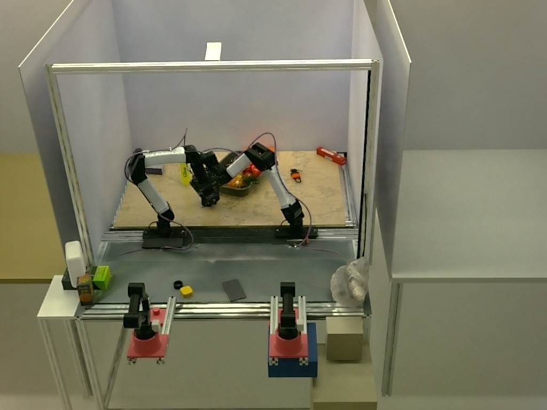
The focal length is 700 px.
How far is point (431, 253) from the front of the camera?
310.3 centimetres

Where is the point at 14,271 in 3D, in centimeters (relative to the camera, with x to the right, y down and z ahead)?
(-113.6, 29.1, 306.0)

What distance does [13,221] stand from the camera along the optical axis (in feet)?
11.083

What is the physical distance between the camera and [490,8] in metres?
3.411

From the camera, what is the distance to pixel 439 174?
11.959 feet

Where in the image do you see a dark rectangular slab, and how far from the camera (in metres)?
(235, 286), 2.920 metres

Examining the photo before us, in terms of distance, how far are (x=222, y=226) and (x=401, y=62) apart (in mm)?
1176

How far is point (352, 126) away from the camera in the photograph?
3.556m

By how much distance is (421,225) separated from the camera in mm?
3278

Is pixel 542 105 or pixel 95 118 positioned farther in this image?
pixel 542 105

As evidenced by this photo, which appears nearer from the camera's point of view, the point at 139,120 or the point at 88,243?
the point at 88,243

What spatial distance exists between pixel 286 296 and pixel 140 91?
1.774 meters

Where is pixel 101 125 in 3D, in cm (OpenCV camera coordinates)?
(-80.2, -36.9, 325.0)

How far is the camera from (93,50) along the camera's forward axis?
3.132m

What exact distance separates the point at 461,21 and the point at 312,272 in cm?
149.0

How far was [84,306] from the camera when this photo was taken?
2.845 m

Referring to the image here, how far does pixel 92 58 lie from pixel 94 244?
0.828 metres

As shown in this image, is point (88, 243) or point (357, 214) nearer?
point (88, 243)
